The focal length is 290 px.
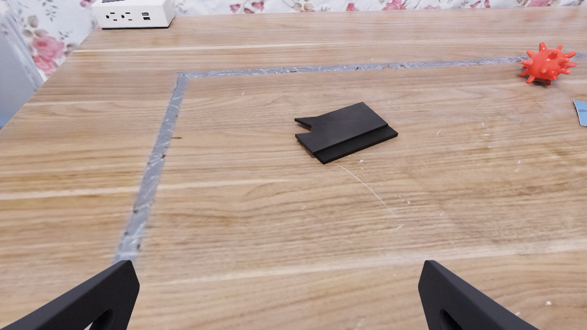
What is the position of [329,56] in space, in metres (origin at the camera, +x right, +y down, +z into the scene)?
(0.068, -0.202, 0.546)

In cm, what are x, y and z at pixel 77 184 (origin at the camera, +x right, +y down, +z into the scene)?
(-24.1, 2.2, 32.8)

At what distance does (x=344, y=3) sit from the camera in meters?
0.701

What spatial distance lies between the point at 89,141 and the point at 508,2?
0.952 metres

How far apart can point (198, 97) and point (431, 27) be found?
0.529 m

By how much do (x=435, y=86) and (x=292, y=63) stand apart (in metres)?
0.245

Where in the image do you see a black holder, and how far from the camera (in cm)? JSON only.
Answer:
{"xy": [337, 137], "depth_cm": 37.1}

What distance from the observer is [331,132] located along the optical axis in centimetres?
37.7

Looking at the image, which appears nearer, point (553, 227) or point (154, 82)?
point (553, 227)

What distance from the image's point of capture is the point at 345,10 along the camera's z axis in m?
0.711

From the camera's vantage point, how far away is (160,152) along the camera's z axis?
365 mm

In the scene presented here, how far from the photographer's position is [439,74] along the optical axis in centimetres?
50.5

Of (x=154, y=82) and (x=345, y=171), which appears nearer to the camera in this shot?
(x=345, y=171)

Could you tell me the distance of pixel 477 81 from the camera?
491mm

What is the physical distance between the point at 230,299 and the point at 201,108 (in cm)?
28.0

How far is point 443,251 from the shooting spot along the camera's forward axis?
27.8 centimetres

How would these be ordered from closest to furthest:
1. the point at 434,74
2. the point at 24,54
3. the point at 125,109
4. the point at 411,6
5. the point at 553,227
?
the point at 553,227 < the point at 125,109 < the point at 434,74 < the point at 411,6 < the point at 24,54

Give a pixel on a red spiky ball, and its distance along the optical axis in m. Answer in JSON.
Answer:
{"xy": [537, 68], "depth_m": 0.468}

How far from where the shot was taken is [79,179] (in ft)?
1.096
